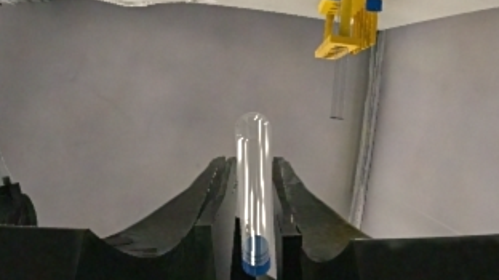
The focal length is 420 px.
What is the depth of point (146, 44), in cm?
84.7
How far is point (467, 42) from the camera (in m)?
0.628
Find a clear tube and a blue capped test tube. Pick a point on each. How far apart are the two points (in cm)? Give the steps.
Clear tube: at (339, 103), depth ~ 54.2 cm
Blue capped test tube: at (251, 140), depth ~ 12.6 cm
Gap across the image ~ 13.6 cm
Depth gap = 54.2 - 12.6 = 41.6 cm
Total distance = sqrt(gap across the image**2 + depth gap**2) = sqrt(13.6**2 + 41.6**2) = 43.8 cm
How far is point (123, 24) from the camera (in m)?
0.830
